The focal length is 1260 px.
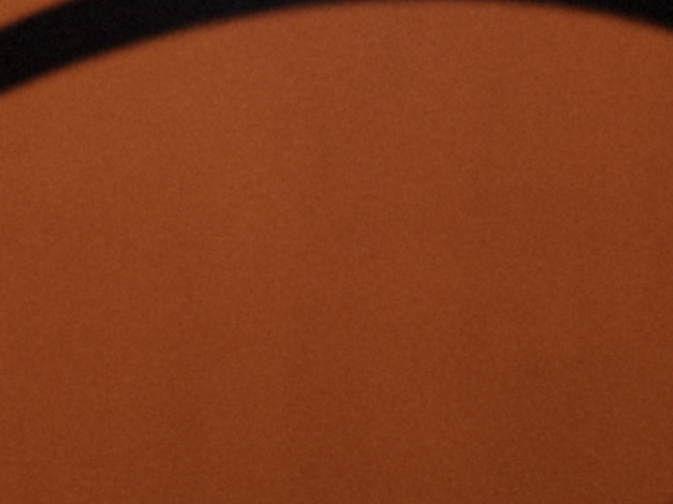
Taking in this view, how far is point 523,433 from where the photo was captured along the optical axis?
0.053 metres

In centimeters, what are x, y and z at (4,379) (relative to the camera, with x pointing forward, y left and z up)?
(5.9, 1.5, -0.6)

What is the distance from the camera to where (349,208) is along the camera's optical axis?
5.5 centimetres

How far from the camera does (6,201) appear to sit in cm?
6.1

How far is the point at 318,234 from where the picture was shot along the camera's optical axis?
55mm

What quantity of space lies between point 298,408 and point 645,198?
1.7cm

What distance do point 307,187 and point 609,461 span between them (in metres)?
0.018

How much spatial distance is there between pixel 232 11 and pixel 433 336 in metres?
0.018

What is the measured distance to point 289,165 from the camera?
0.056 meters

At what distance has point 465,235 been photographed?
54 mm

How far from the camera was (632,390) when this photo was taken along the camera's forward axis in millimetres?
53

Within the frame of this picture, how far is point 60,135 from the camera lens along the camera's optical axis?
0.197 feet

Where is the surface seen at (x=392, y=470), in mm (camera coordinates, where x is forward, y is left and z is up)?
(53, -2, -9)

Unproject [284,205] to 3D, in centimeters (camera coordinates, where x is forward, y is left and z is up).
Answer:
(5.5, 0.2, 0.2)

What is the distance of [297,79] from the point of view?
0.057 meters
